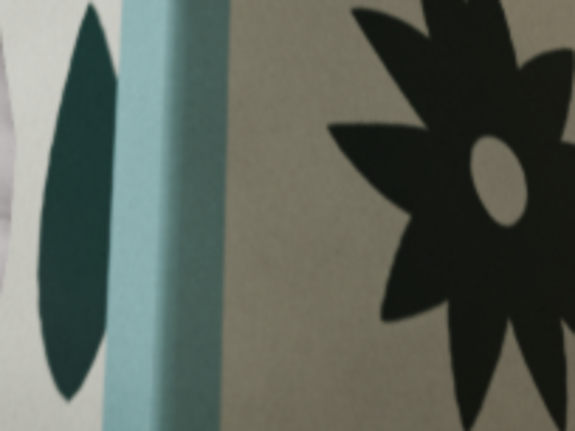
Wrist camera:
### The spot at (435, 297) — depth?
About 0.104 m from the camera.

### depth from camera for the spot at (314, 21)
0.101 m from the camera.

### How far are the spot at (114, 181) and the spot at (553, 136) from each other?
0.041 m or so.

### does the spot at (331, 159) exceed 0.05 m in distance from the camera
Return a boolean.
True

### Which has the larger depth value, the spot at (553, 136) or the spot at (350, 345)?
The spot at (553, 136) is farther.

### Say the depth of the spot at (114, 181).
The depth is 0.090 m.

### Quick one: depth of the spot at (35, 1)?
The spot at (35, 1) sits about 0.101 m away.

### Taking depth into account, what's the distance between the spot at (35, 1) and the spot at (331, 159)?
About 0.022 m, straight-line.

